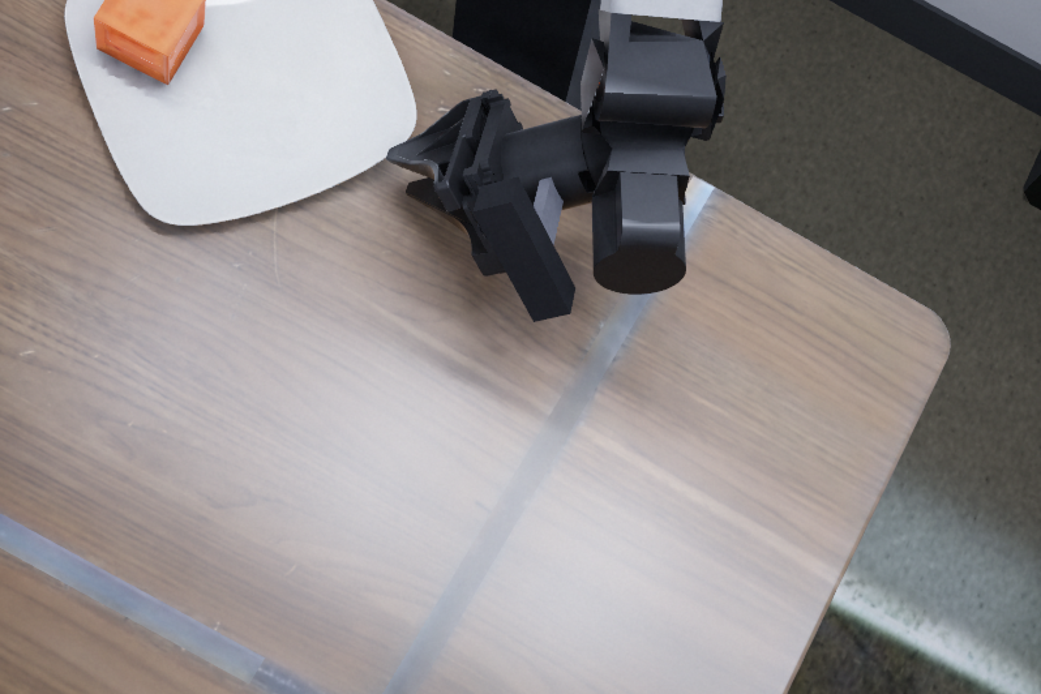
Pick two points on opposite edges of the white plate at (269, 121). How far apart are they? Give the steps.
Physical size ≈ 21.1 cm
Edge pixels: (96, 121), (384, 25)
Size in pixels = √((384 − 96)² + (121 − 25)²) = 304 px
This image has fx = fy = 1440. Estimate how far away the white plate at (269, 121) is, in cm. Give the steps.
Depth = focal length × physical size ÷ size in pixels = 1440 × 21.1 ÷ 304 = 99.9 cm
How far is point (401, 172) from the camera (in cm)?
104.0
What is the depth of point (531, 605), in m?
0.94
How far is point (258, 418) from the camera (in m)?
0.95
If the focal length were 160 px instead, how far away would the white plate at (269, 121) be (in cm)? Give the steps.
Depth = focal length × physical size ÷ size in pixels = 160 × 21.1 ÷ 304 = 11.1 cm
